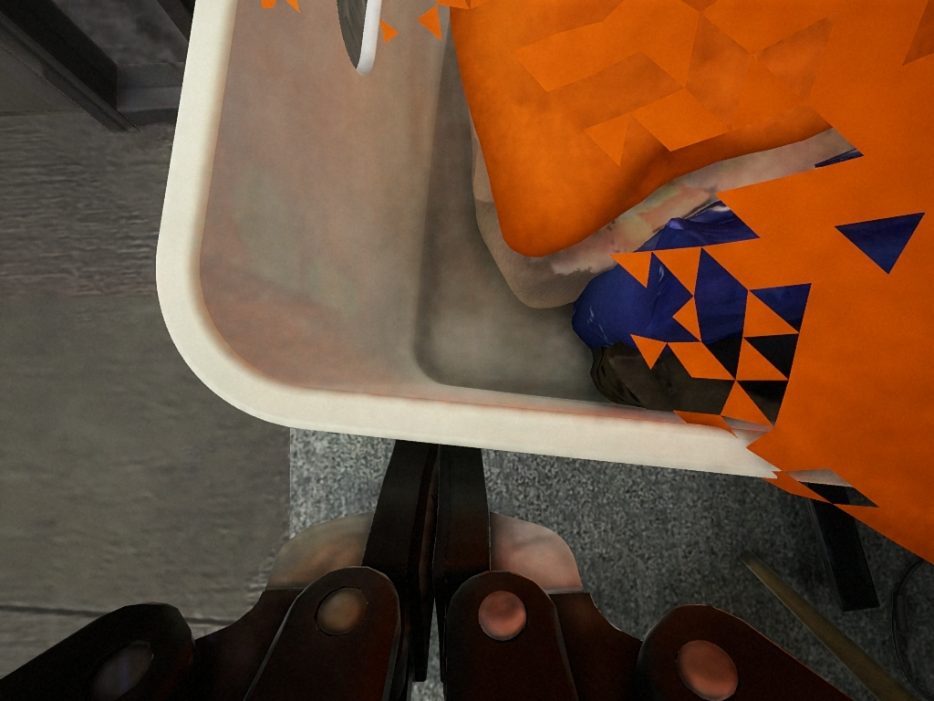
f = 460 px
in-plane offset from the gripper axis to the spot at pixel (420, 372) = left 1.6 cm, down 3.3 cm
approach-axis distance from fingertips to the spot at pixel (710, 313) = 4.4 cm
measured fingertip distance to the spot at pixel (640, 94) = 10.0 cm
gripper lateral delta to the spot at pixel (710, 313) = right 7.2 cm
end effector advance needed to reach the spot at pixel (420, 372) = 10.4 cm
